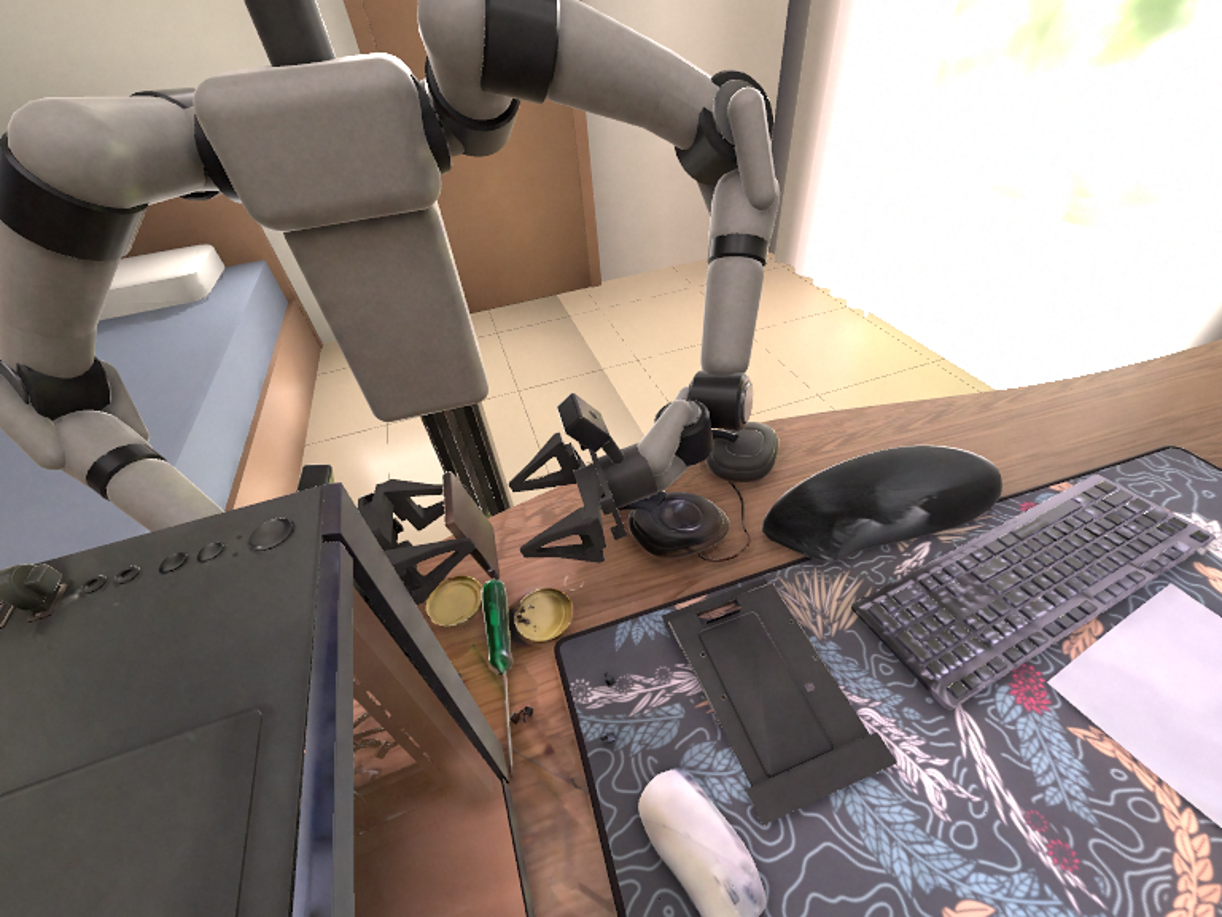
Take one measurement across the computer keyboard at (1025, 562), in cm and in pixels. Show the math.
Actual size ~ 14.6 cm
Endpoints: (1001, 524), (1071, 631)
Apparent size = sqrt((1071 - 1001)**2 + (631 - 524)**2) = 128 px
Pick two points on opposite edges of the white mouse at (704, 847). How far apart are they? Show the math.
Actual size ~ 6.0 cm
Endpoints: (671, 871), (733, 827)
Apparent size = sqrt((733 - 671)**2 + (871 - 827)**2) = 76 px
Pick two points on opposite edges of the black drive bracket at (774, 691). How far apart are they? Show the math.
Actual size ~ 13.2 cm
Endpoints: (714, 721), (825, 666)
Apparent size = sqrt((825 - 714)**2 + (721 - 666)**2) = 124 px
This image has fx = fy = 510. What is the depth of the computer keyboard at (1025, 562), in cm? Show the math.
Depth = focal length * actual size / apparent size = 510 * 14.6 / 128 = 58.2 cm
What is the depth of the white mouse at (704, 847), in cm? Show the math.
Depth = focal length * actual size / apparent size = 510 * 6.0 / 76 = 40.3 cm
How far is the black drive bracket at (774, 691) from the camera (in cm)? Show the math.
Depth = focal length * actual size / apparent size = 510 * 13.2 / 124 = 54.3 cm
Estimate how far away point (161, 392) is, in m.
1.622
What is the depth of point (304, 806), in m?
0.148
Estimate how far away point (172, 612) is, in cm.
20.2
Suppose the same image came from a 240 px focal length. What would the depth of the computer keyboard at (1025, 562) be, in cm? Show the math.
Depth = focal length * actual size / apparent size = 240 * 14.6 / 128 = 27.4 cm
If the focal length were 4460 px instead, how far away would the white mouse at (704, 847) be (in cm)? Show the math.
Depth = focal length * actual size / apparent size = 4460 * 6.0 / 76 = 352.1 cm
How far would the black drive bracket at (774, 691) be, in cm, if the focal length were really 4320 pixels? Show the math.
Depth = focal length * actual size / apparent size = 4320 * 13.2 / 124 = 459.9 cm
